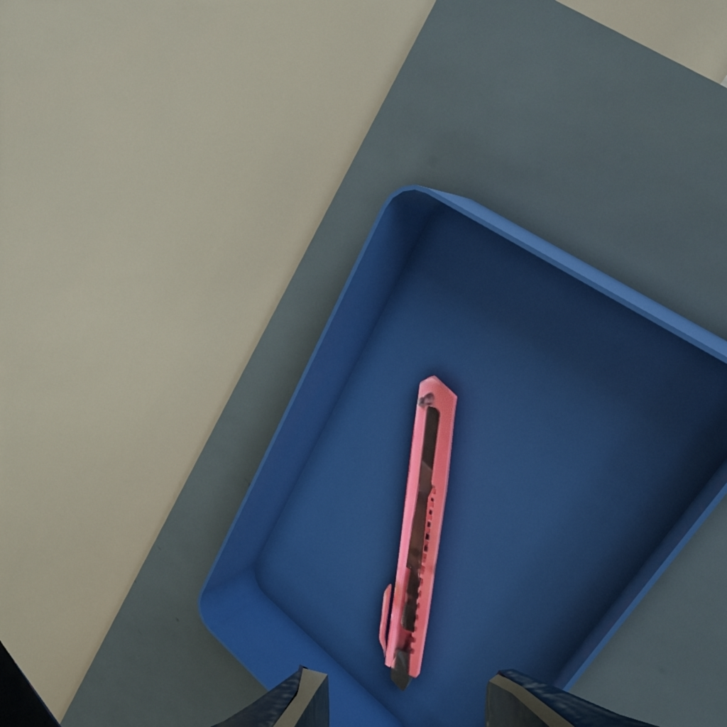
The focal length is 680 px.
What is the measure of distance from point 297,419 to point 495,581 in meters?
0.097

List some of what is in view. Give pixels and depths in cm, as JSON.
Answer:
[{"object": "pink utility knife", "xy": [436, 463], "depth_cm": 25.5}]

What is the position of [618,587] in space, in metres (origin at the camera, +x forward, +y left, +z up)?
(0.235, -0.087, -0.077)

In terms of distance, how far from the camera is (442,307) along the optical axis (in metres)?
0.255

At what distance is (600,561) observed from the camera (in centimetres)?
23.7

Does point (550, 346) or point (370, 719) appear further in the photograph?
point (370, 719)

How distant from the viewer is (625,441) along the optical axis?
22.8cm

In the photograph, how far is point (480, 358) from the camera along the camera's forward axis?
0.250 meters

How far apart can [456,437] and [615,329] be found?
2.77 inches

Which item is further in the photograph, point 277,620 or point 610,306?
point 277,620

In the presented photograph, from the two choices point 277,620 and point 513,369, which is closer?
point 513,369

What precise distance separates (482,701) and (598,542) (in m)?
0.083

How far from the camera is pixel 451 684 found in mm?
272

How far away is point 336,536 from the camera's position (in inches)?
11.47

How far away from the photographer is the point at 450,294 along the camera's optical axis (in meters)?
0.253

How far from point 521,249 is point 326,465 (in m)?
0.120

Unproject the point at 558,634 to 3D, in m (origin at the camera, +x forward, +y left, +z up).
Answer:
(0.247, -0.071, -0.098)

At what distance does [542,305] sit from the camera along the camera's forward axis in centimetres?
23.6
